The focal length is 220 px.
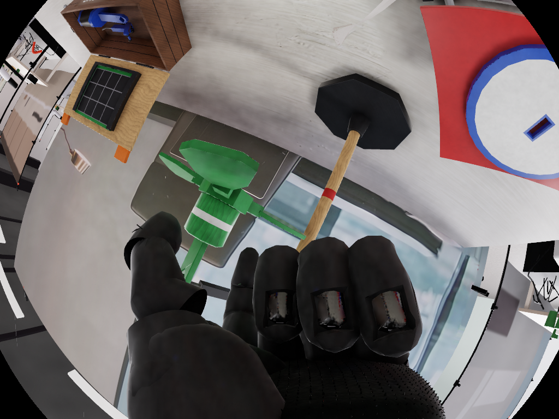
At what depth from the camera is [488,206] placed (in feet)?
0.927

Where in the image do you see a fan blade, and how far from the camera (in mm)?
(216, 169), 106 mm

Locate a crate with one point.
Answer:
[152,29]

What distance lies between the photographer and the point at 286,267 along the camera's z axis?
0.071m

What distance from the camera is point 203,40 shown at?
10.38 inches

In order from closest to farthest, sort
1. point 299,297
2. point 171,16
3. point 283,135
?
point 299,297, point 171,16, point 283,135

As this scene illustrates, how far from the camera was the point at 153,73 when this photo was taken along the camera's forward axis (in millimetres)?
280

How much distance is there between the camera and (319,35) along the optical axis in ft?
0.631

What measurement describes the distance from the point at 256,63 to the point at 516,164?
1.196 feet

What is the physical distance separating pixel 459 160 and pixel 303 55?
230 millimetres

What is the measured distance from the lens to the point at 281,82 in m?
0.309

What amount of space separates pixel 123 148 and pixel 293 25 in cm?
32.8

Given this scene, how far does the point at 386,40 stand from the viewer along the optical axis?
0.516 ft

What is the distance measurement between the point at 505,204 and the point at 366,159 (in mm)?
307

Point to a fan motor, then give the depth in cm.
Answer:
[207, 217], 16.4 cm

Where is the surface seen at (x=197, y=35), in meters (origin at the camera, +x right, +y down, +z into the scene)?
(-0.135, -0.287, 0.256)

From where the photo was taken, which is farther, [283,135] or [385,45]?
[283,135]

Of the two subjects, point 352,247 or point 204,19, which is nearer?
point 352,247

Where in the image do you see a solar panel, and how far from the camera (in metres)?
(109, 81), 0.274 metres

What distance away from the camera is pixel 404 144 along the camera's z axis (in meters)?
0.303

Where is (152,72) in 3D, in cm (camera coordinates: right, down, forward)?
(-22.4, -24.2, 28.0)
